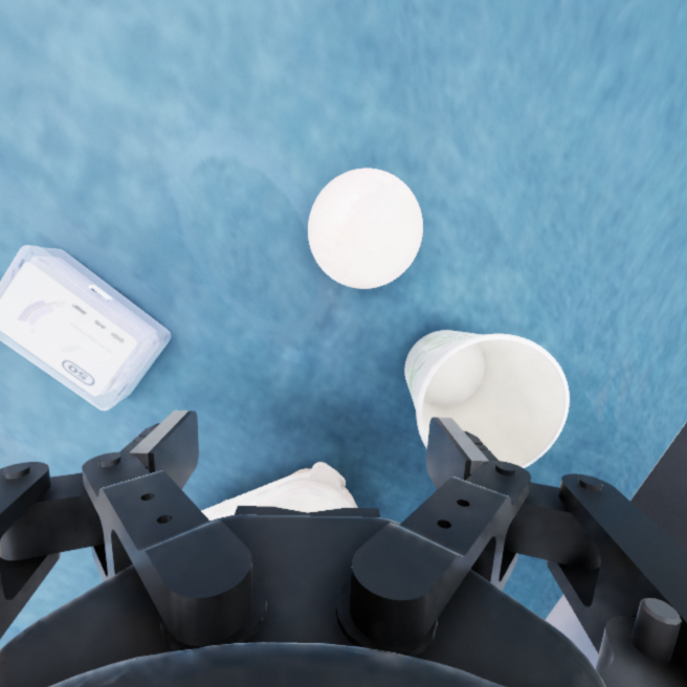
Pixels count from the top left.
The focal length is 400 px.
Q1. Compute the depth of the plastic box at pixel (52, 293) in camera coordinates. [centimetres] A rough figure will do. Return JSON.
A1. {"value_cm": 22}

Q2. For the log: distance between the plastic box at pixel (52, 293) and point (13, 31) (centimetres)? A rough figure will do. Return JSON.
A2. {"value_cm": 15}

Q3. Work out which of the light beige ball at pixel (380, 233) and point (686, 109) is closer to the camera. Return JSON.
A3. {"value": "light beige ball at pixel (380, 233)"}

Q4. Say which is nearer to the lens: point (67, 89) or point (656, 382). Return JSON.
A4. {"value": "point (67, 89)"}

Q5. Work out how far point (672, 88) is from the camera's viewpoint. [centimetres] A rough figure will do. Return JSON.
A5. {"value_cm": 25}

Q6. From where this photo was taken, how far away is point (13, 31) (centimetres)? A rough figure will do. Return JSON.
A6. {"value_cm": 23}

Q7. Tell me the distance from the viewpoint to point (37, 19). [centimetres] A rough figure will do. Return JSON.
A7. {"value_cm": 23}

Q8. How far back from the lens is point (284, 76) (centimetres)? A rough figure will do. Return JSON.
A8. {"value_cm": 24}

